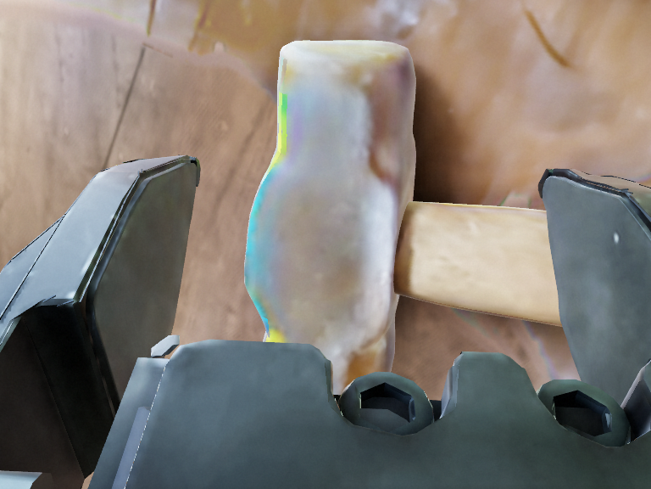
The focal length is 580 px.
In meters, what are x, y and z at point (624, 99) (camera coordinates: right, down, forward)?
(0.077, -0.037, 0.150)

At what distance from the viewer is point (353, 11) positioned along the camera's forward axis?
15.7 centimetres

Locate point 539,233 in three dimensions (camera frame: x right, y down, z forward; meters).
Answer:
(0.052, -0.003, 0.142)

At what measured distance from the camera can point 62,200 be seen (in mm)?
209

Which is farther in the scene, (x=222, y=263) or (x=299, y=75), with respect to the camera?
(x=222, y=263)

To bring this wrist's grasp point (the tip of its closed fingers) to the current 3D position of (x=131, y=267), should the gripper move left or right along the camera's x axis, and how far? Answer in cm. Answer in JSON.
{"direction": "left", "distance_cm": 3.2}

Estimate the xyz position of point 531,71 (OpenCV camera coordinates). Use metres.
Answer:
(0.054, -0.045, 0.152)

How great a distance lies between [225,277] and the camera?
0.671 ft

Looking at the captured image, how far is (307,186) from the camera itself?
0.459 feet

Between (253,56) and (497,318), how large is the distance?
0.109 m

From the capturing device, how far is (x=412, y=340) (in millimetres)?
196

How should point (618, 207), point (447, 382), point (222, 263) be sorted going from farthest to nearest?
point (222, 263) > point (618, 207) > point (447, 382)

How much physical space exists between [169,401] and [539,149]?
151mm

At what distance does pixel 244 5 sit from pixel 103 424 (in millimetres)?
130

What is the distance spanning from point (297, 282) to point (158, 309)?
0.229 ft

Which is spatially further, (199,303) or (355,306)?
(199,303)

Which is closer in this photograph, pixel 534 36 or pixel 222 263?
pixel 534 36

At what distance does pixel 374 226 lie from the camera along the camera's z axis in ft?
0.460

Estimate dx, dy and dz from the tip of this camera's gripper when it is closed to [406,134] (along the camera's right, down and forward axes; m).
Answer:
(0.012, -0.013, 0.033)

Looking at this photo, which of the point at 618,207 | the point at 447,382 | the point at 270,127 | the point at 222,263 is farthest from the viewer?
the point at 222,263

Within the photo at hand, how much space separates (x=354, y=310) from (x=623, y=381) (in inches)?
3.23

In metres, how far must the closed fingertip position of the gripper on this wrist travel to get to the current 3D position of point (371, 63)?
0.033

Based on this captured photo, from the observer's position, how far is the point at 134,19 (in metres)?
0.174

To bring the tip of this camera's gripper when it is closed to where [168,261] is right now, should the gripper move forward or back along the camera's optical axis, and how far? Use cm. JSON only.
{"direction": "back", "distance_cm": 2.1}

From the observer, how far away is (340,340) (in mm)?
156

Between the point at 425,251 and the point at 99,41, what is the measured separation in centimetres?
11.9

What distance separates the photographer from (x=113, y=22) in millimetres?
176
